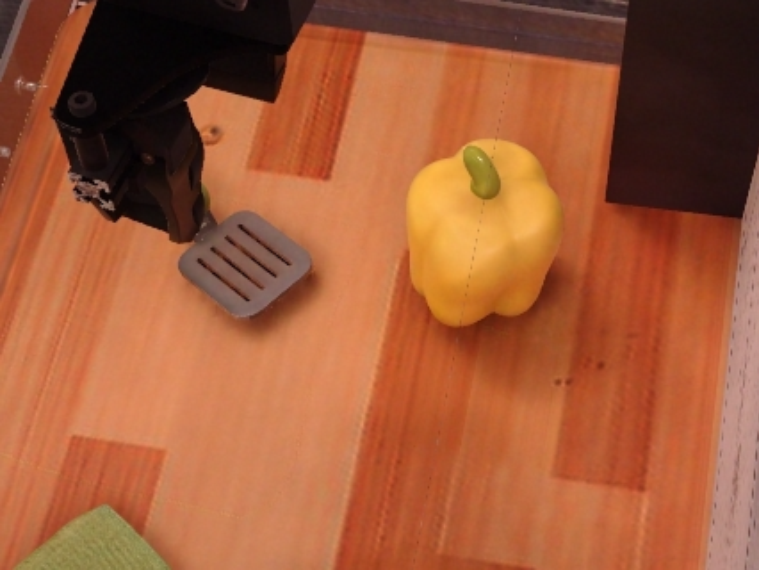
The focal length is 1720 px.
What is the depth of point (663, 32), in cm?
50.1
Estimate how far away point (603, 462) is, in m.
0.534
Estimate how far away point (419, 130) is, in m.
0.600
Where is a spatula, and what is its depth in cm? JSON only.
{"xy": [232, 232], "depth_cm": 57.5}
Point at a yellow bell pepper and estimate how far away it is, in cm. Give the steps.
Location: (440, 246)
Endpoints: (408, 245), (564, 214)
Size in the image = √((564 − 408)² + (245 − 214)²) = 159 px
Physical size ≈ 5.0 cm
Depth = focal length × physical size ÷ size in the image = 1720 × 5.0 ÷ 159 = 54.1 cm
